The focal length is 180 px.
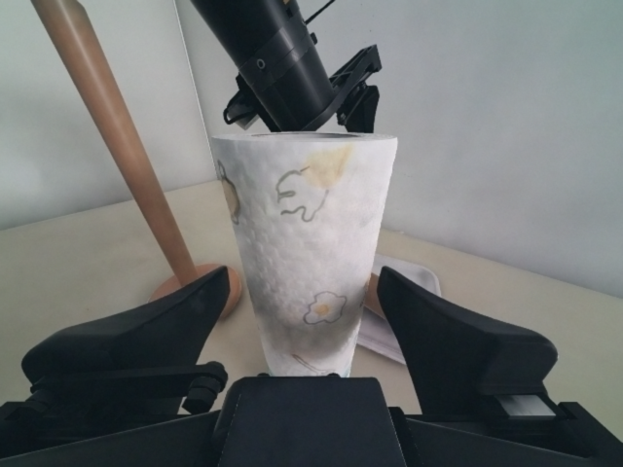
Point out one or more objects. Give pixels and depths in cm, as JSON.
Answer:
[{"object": "wooden paper towel holder", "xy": [67, 23], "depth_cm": 12.6}, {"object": "white paper towel roll", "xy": [320, 239], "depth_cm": 6.8}]

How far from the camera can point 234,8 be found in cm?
10.2

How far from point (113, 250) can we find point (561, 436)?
2.020 ft

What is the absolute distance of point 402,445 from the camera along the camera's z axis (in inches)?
1.04

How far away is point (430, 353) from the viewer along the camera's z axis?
0.07m

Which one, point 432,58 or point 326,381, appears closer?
point 326,381

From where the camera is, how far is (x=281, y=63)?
0.12 meters

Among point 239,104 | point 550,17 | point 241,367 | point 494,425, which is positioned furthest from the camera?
point 550,17

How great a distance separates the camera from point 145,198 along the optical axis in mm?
193

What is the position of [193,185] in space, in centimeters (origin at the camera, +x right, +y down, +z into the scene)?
(-51.3, -20.9, 79.3)

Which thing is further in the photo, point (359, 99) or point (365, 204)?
point (359, 99)

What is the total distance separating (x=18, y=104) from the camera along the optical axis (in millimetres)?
431

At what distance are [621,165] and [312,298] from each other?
48.7cm

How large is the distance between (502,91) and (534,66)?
3.6cm

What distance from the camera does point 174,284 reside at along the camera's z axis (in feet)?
0.97

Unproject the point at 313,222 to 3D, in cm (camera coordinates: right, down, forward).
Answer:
(0.1, -0.4, 6.5)

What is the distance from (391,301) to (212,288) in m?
0.10

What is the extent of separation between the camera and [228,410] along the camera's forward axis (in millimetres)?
26
